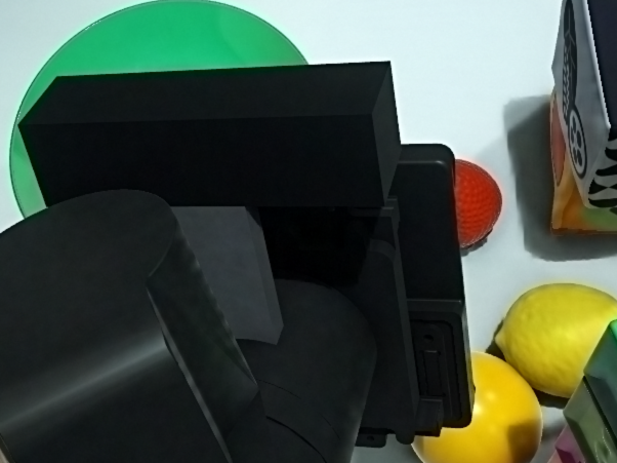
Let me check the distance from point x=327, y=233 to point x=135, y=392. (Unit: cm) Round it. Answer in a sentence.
A string stretched from point x=327, y=233 to point x=135, y=392 would measure 13 cm.
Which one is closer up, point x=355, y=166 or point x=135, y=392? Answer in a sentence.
Between point x=355, y=166 and point x=135, y=392, the one more in the foreground is point x=135, y=392.
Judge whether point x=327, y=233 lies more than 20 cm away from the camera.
Yes
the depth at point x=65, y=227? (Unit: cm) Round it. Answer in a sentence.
The distance from the camera to point x=65, y=227 is 24 cm.
